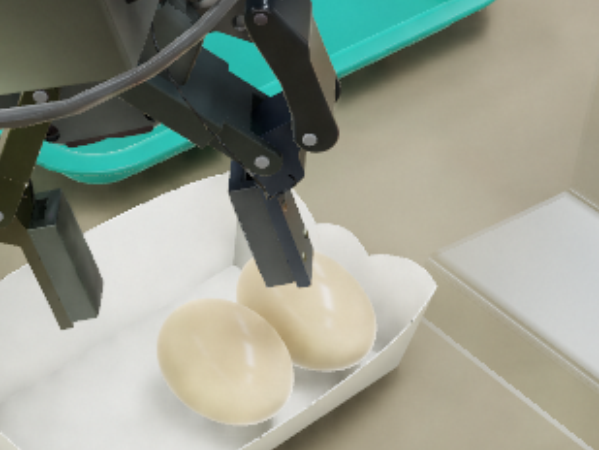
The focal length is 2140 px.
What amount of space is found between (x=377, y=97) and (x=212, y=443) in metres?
0.242

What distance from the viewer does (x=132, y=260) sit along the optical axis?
0.827 meters

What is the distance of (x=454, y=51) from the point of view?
3.276ft

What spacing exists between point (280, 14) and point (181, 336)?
0.511 feet

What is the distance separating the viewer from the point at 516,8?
1.030 metres

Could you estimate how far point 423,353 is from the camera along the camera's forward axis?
2.697ft

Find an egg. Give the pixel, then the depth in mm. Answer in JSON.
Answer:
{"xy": [231, 377], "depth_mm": 755}

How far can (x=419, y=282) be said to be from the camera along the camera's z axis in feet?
2.620

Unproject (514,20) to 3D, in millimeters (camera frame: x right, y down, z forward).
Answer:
(101, -96, 1021)

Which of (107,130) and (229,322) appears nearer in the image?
(107,130)

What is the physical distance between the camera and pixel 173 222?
0.836 meters

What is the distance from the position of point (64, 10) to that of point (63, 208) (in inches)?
5.81

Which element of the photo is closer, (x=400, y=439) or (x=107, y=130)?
(x=107, y=130)

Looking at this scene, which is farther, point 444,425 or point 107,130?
point 444,425

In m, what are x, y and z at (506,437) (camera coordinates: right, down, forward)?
(0.075, 0.077, 0.785)

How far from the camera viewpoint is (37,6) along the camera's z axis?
59.6 centimetres

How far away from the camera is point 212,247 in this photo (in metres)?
0.852

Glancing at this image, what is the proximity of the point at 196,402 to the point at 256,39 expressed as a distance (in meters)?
0.161
